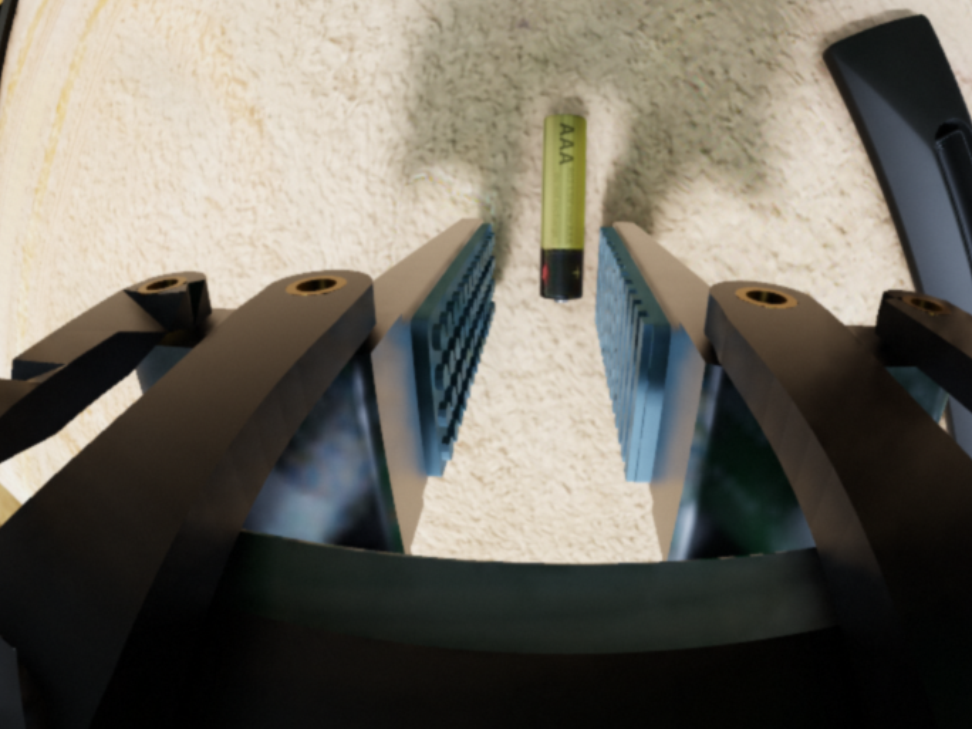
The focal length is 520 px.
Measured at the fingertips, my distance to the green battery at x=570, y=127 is 3.4cm.
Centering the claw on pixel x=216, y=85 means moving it 9.6cm left and 5.3cm up.
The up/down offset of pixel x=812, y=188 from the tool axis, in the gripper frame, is 2.0cm up.
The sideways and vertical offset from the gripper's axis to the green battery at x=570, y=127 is 0.6cm right and 3.2cm up.
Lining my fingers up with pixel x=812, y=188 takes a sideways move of 7.1cm right.
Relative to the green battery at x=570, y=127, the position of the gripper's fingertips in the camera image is lower.
